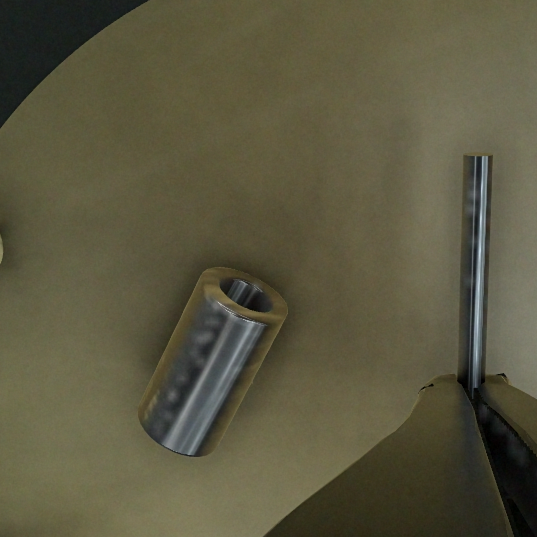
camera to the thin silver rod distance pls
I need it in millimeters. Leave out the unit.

105

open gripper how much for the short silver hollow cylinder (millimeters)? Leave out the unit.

13

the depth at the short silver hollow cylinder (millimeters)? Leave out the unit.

112

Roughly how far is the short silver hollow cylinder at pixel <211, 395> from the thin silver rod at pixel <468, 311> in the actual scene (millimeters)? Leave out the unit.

37

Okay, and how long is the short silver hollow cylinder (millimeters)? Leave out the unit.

27

